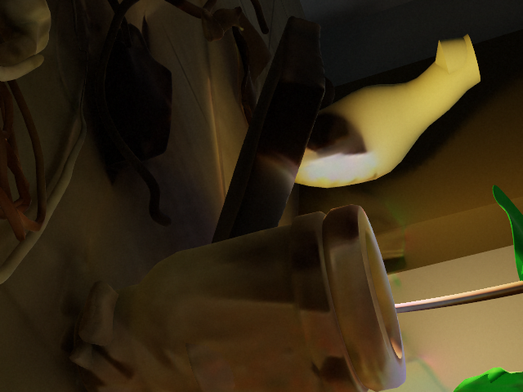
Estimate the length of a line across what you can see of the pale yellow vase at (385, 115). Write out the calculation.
True size ≈ 9.7 cm
Opposite edges: (368, 85), (407, 152)
Apparent size = sqrt((407 - 368)^2 + (152 - 85)^2) = 78 px
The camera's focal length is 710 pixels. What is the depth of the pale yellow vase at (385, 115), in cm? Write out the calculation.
Distance = focal length * true size / apparent size = 710 * 9.7 / 78 = 88.3 cm
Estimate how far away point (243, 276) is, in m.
0.352
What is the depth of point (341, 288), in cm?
32.9
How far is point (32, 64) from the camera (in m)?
0.345
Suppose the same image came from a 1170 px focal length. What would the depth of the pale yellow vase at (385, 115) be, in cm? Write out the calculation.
Distance = focal length * true size / apparent size = 1170 * 9.7 / 78 = 145.5 cm
